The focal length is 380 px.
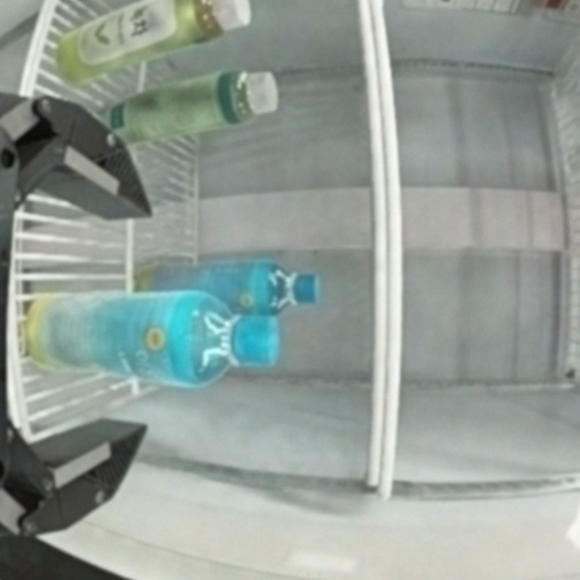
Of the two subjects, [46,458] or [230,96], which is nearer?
[46,458]

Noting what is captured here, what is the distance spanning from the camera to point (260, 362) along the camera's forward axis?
22.9 cm

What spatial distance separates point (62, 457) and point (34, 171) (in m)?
0.09

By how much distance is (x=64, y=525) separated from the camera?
0.311 ft

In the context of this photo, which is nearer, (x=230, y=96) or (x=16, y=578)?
(x=16, y=578)

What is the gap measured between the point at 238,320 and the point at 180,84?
24.9cm

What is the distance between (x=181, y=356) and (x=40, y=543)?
0.14m

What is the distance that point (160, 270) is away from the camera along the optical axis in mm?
412

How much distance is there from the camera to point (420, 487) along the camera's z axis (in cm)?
21.8

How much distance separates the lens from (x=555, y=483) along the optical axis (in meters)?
0.19

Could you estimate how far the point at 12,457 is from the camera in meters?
0.08

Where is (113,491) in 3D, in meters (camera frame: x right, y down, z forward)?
(-0.072, 0.080, 0.129)

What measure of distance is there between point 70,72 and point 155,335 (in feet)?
0.87

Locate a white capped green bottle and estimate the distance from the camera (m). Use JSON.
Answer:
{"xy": [189, 7], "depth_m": 0.234}

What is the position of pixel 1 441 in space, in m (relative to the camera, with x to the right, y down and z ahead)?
(-0.063, 0.032, 0.063)

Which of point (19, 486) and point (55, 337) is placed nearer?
point (19, 486)

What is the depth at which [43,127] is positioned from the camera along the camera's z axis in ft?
0.32

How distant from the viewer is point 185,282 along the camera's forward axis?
0.40 m
